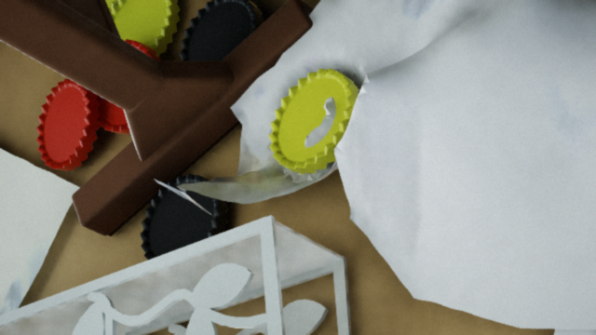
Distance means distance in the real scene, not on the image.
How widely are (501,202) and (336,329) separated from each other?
0.07 meters

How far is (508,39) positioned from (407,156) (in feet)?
0.13

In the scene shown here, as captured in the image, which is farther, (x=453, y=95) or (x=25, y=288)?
(x=25, y=288)

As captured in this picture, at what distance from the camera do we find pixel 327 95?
38.9 cm

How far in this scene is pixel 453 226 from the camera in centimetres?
33.8

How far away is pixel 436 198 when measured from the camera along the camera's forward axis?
0.34 meters

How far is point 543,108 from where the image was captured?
1.061 feet

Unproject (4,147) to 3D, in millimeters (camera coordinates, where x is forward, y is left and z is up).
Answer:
(494, 108, 7)

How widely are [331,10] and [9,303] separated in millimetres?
151

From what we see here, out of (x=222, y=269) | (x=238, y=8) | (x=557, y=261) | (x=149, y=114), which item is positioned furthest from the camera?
(x=238, y=8)

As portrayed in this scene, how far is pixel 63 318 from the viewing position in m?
0.40

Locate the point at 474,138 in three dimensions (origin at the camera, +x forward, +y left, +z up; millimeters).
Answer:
(330, -43, 7)

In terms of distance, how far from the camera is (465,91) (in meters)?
0.33

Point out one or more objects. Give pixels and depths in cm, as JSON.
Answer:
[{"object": "red disc", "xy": [59, 151], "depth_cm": 46.3}]

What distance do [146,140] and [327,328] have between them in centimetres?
8.7

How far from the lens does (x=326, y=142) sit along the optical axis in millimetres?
380

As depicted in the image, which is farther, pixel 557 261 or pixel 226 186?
pixel 226 186

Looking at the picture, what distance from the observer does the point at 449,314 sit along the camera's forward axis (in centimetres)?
35.1
